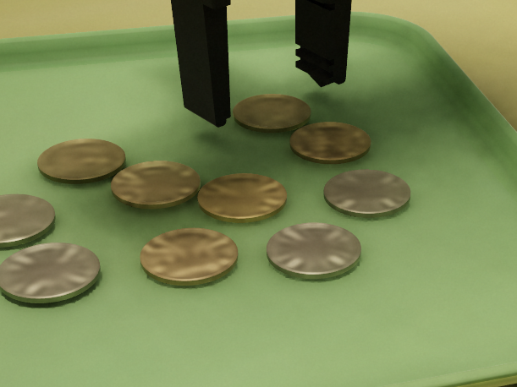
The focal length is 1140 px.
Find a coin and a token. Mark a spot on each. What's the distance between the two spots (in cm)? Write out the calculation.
Coin: pixel (271, 113), depth ≈ 35.0 cm
Token: pixel (244, 197), depth ≈ 30.8 cm
Gap across the image ≈ 2.8 cm
Depth gap = 35.0 - 30.8 = 4.2 cm
Total distance = √(gap across the image² + depth gap²) = √(2.8² + 4.2²) = 5.0 cm
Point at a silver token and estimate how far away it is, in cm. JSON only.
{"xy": [46, 284], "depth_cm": 27.0}
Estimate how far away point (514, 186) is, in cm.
32.3
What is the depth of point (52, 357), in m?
0.251
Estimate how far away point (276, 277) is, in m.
0.281
